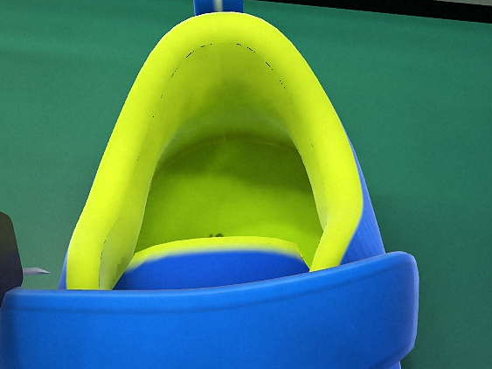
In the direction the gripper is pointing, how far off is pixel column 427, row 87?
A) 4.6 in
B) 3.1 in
A)
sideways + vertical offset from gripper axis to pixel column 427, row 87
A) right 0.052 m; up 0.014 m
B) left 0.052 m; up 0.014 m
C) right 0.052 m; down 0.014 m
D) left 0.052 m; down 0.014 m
C)
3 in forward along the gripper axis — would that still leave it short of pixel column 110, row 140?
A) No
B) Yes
A)
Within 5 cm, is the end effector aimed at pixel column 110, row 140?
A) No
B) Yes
B)
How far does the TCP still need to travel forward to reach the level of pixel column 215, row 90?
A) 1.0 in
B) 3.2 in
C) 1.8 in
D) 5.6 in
C)
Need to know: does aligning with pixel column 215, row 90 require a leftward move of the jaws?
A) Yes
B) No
A)
